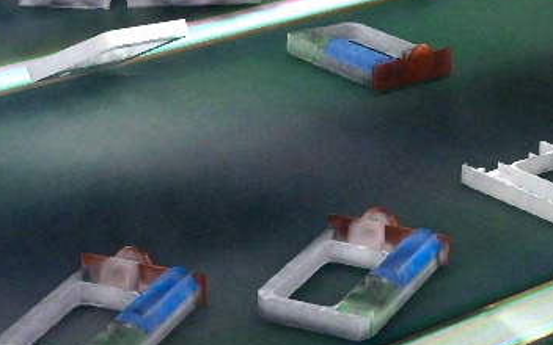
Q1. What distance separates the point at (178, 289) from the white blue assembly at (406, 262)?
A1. Around 113 mm.

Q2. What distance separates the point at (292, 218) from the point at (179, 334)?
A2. Around 150 mm.

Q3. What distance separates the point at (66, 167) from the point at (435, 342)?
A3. Around 293 mm.

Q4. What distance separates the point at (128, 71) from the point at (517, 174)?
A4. Around 299 mm.

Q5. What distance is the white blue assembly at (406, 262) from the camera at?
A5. Around 946 mm.

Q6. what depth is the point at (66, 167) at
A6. Around 1105 mm.

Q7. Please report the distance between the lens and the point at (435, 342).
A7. Around 901 mm.

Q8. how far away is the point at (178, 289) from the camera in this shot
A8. Around 917 mm.

